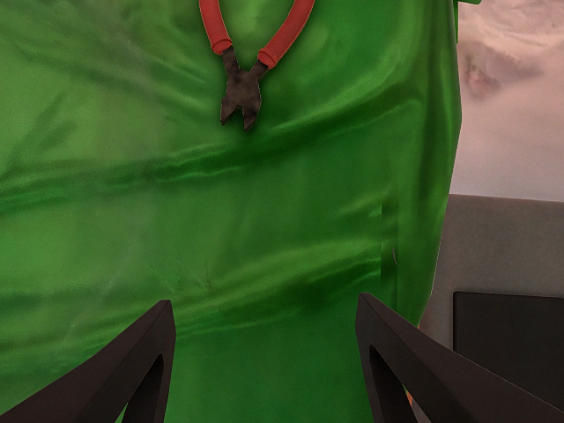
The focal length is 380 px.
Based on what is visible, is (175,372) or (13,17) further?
(13,17)

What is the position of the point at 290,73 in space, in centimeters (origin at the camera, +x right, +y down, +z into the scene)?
(0.7, -11.7, 32.5)

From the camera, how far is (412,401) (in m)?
0.52

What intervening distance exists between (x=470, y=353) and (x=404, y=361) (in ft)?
1.58

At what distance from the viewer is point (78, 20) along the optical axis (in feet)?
1.06

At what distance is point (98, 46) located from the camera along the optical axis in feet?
1.05

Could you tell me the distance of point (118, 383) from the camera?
0.235 feet

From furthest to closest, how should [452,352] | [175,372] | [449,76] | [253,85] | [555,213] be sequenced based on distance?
[555,213] → [449,76] → [253,85] → [175,372] → [452,352]

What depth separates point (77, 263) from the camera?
0.30 metres

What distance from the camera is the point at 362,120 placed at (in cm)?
32.2

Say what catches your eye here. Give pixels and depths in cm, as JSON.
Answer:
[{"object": "red handled pliers", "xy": [238, 81], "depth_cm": 31.1}]

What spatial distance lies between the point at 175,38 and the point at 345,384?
0.31m

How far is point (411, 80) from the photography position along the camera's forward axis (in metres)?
0.33

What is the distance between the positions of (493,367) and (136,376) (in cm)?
52.8

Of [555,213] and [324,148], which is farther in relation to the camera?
[555,213]

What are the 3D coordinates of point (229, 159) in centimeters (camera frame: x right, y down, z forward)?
(-4.2, -4.2, 30.5)

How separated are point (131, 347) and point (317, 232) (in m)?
0.24

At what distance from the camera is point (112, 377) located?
2.72 inches
